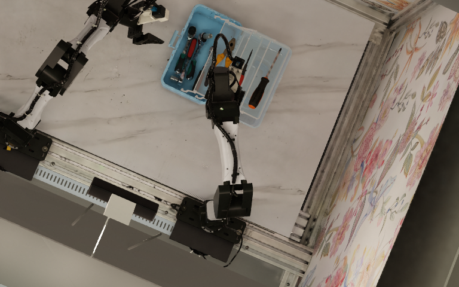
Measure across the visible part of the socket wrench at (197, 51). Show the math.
True size ≈ 14.4 cm
Endpoints: (185, 77), (206, 33)
Size in the image = √((206 - 185)² + (77 - 33)²) = 49 px
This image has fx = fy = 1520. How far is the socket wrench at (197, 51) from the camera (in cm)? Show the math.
Distance from the camera = focal length × true size / size in the image = 1520 × 14.4 / 49 = 446.7 cm
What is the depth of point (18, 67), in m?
4.41
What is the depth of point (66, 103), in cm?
442.1
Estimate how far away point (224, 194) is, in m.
3.98
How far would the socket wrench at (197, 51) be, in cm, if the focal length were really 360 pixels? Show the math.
Distance from the camera = focal length × true size / size in the image = 360 × 14.4 / 49 = 105.8 cm
